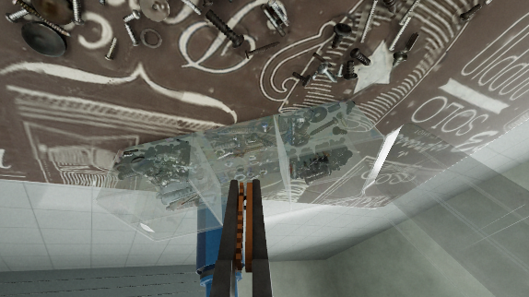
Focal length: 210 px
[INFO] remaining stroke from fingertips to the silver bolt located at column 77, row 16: 3.6 centimetres.
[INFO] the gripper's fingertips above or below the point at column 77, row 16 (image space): Below.
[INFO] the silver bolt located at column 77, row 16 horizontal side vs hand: Left.
